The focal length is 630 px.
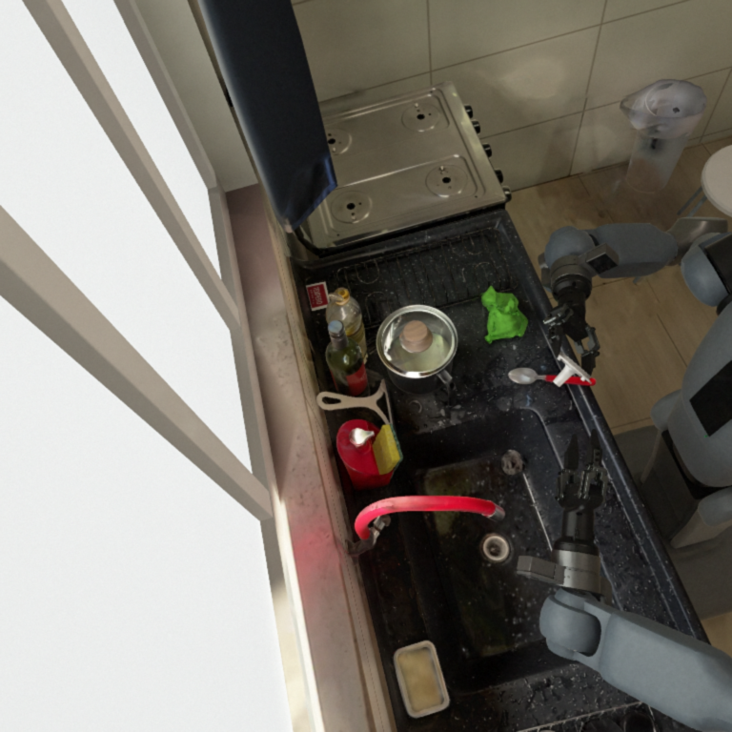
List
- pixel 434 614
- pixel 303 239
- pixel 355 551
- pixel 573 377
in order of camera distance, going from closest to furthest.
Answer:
1. pixel 355 551
2. pixel 434 614
3. pixel 573 377
4. pixel 303 239

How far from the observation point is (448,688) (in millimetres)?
1153

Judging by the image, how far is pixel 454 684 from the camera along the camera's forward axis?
1.172 metres

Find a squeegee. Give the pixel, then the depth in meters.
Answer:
(347, 400), 1.327 meters

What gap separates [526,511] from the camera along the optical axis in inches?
54.41

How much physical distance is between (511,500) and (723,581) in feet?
2.537

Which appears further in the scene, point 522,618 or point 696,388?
point 522,618

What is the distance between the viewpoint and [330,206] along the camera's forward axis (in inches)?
67.32

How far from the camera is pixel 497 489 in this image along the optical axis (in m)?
1.414

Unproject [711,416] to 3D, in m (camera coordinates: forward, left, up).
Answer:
(1.022, -0.562, -0.081)

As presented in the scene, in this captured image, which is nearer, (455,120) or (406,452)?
(406,452)

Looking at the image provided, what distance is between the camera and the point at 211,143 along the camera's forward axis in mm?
1278

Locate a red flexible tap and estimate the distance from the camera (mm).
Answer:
(441, 501), 913 mm

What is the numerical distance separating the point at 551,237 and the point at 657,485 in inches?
29.57

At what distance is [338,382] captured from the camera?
1324mm

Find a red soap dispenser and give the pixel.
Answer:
(362,454)

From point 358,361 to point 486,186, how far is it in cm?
69.6

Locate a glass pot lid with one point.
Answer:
[434, 341]

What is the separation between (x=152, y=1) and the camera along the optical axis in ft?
3.340

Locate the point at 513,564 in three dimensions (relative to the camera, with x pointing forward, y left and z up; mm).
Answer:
(1337, -313, -423)

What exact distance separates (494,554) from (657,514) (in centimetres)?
59.9
